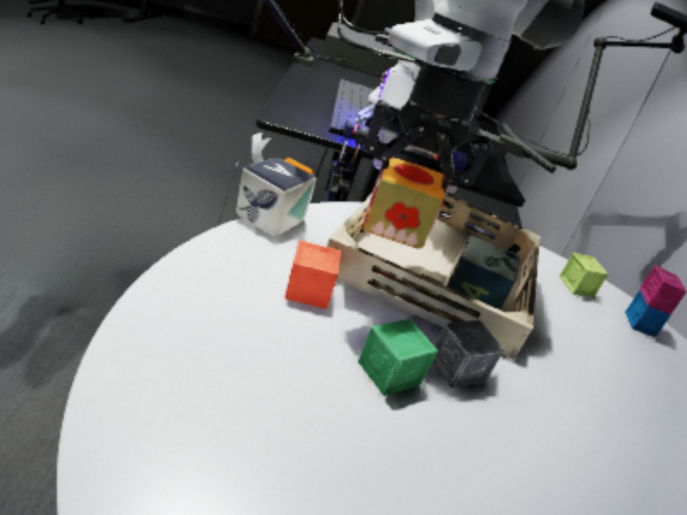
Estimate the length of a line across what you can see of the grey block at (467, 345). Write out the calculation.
True size ≈ 7.3 cm
Edge pixels: (466, 322), (471, 383)
Apparent size = √((471 - 466)² + (383 - 322)²) = 61 px
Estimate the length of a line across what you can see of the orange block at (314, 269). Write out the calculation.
True size ≈ 7.3 cm
Edge pixels: (306, 304), (321, 246)
Apparent size = √((321 - 306)² + (304 - 246)²) = 60 px
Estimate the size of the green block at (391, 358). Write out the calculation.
True size ≈ 7.4 cm
Edge pixels: (368, 376), (423, 335)
Apparent size = √((423 - 368)² + (376 - 335)²) = 69 px
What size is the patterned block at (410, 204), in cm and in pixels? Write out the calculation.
True size ≈ 8.2 cm
Edge pixels: (371, 191), (438, 214)
Apparent size = √((438 - 371)² + (214 - 191)²) = 71 px
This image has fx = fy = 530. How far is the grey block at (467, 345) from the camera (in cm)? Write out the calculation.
Depth = focal length × true size / apparent size = 530 × 7.3 / 61 = 63.4 cm
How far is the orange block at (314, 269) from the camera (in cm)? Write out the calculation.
Depth = focal length × true size / apparent size = 530 × 7.3 / 60 = 64.5 cm
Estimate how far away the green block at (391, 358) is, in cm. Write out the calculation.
Depth = focal length × true size / apparent size = 530 × 7.4 / 69 = 56.8 cm
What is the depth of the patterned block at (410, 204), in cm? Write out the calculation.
Depth = focal length × true size / apparent size = 530 × 8.2 / 71 = 61.2 cm
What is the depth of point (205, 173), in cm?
228.6
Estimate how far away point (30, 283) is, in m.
1.370
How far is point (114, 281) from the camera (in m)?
1.532
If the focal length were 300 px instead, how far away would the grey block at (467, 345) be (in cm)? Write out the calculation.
Depth = focal length × true size / apparent size = 300 × 7.3 / 61 = 35.9 cm
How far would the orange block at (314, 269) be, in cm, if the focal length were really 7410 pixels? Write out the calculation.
Depth = focal length × true size / apparent size = 7410 × 7.3 / 60 = 901.5 cm
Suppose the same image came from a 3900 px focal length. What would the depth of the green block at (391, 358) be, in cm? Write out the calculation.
Depth = focal length × true size / apparent size = 3900 × 7.4 / 69 = 418.3 cm
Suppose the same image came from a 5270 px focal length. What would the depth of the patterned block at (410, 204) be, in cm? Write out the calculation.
Depth = focal length × true size / apparent size = 5270 × 8.2 / 71 = 608.6 cm
